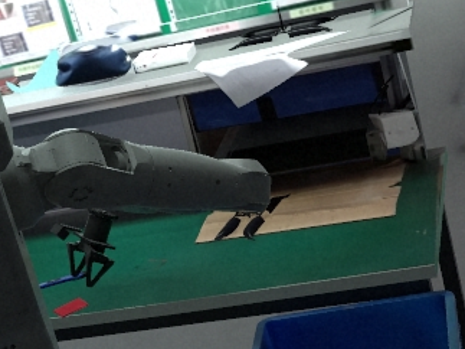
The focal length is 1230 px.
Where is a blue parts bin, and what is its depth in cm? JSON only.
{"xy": [382, 330], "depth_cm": 258.2}
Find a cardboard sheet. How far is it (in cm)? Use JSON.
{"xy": [298, 211], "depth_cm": 297.6}
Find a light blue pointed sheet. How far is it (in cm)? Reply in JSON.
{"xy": [46, 71], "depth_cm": 317.5}
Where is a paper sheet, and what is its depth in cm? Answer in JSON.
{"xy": [272, 71], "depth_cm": 283.9}
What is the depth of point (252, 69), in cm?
285.7
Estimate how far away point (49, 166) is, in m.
2.13
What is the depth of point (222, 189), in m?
2.32
